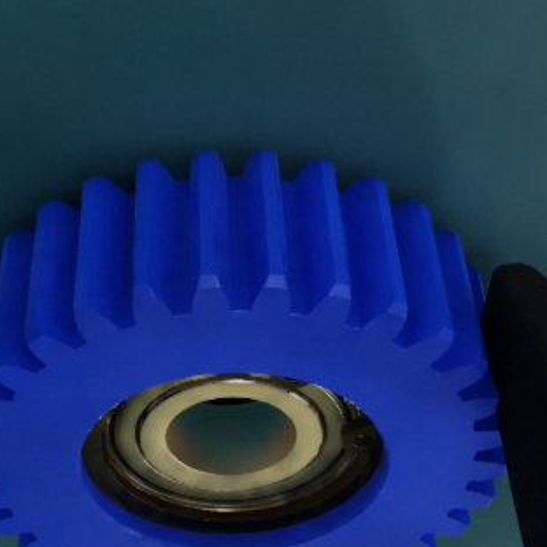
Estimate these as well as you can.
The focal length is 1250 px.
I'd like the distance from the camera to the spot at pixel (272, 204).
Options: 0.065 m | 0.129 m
0.129 m
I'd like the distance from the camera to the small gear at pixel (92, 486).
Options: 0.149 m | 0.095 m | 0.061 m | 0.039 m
0.149 m
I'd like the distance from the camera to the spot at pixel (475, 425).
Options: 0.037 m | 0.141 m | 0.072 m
0.141 m
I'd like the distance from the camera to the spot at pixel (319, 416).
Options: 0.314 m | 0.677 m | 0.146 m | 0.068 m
0.146 m
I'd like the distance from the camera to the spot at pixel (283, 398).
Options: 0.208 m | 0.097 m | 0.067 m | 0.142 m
0.142 m
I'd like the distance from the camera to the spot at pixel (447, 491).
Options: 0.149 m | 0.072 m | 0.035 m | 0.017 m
0.149 m
